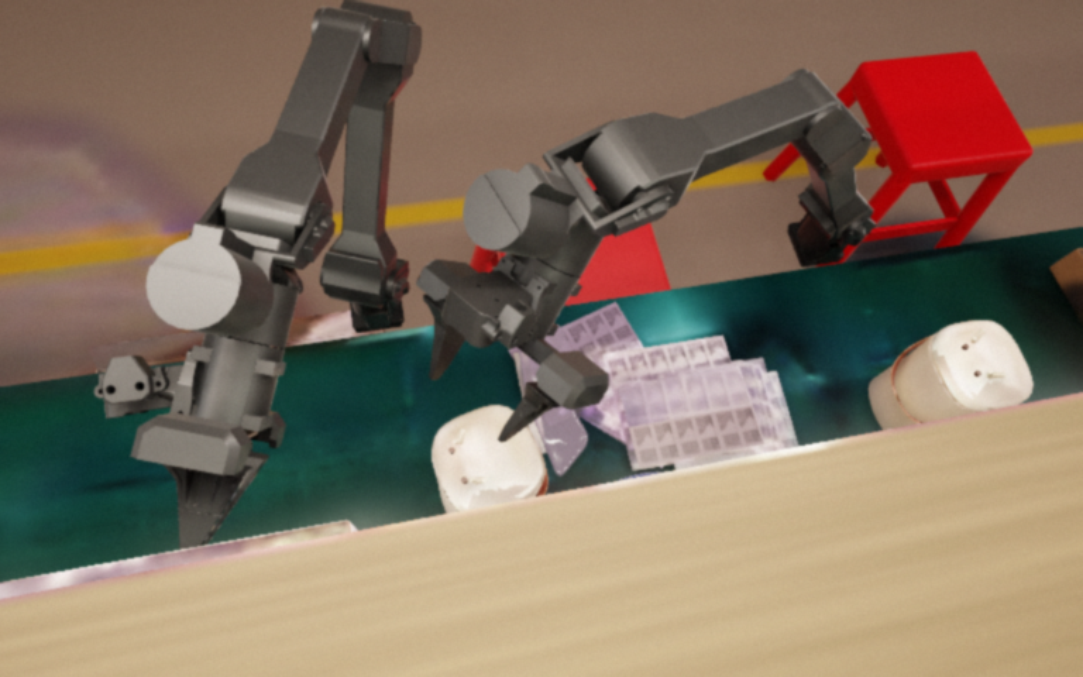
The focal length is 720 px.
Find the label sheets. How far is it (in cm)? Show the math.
Location: (698, 401)
Opposite edges: (628, 426), (751, 403)
Size in the image = sqrt((751 - 628)^2 + (426 - 403)^2) = 125 px
Real size: about 16.4 cm
Depth = focal length * real size / size in the image = 720 * 16.4 / 125 = 94.5 cm
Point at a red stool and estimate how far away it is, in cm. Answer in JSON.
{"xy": [922, 103], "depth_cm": 157.2}
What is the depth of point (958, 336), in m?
0.798
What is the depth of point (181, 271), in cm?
44.4
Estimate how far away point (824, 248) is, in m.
0.986
